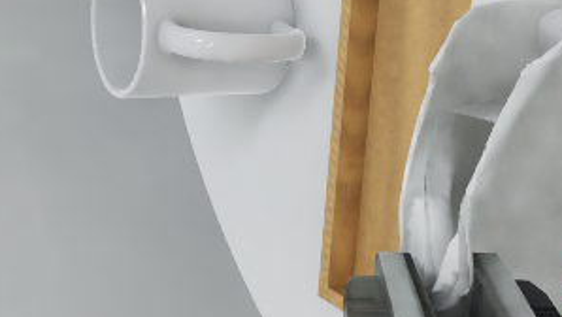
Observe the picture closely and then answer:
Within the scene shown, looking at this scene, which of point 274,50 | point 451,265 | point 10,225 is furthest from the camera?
point 10,225

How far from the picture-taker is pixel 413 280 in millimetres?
151

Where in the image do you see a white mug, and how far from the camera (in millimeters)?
(234, 6), 477 millimeters

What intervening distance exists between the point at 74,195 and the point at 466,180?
747 mm

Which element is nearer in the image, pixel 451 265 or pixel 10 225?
pixel 451 265

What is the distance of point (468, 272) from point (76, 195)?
0.77 m

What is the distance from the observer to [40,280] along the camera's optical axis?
0.80 metres

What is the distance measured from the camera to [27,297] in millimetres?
784

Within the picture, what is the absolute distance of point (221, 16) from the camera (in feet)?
1.55

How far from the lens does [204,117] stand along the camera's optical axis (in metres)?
0.61

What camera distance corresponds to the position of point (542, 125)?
0.557 ft

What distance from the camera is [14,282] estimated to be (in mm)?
790

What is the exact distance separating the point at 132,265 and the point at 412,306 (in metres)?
0.73

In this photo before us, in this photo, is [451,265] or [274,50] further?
[274,50]

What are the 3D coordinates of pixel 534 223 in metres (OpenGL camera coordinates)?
(0.060, -0.015, -0.202)

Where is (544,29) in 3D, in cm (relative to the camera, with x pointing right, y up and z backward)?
(5.9, 2.9, -19.4)

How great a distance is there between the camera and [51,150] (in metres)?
0.91

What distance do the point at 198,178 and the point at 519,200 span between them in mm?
783
